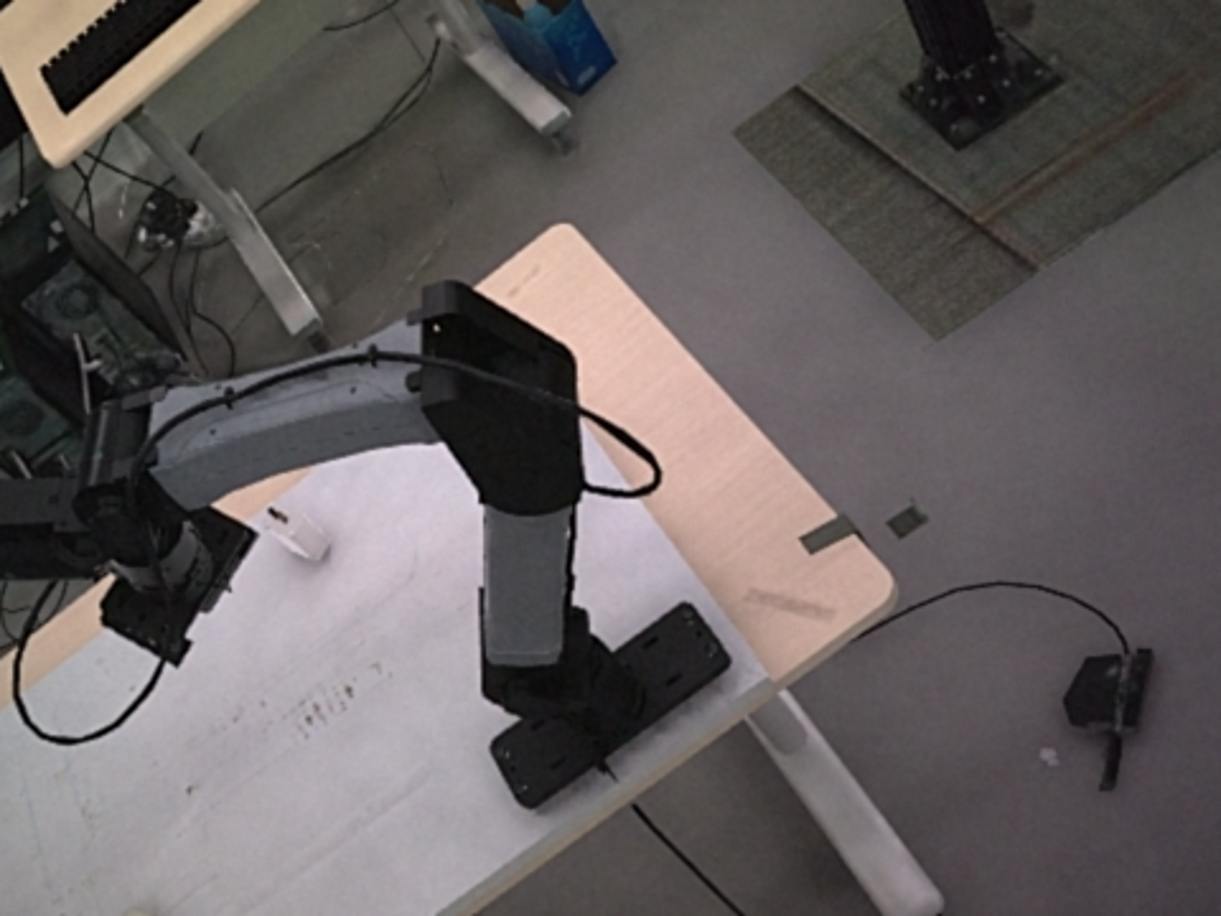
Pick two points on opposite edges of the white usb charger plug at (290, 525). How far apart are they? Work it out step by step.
Physical size ~ 6.7 cm
Edge pixels: (271, 506), (320, 555)
Apparent size = sqrt((320 - 271)**2 + (555 - 506)**2) = 69 px
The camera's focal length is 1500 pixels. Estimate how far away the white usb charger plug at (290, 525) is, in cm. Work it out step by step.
Distance = focal length * physical size / apparent size = 1500 * 6.7 / 69 = 145.7 cm
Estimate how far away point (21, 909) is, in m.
1.412
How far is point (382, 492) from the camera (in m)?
1.466
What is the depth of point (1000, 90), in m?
2.167
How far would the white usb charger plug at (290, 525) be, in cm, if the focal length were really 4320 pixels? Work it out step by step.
Distance = focal length * physical size / apparent size = 4320 * 6.7 / 69 = 419.5 cm
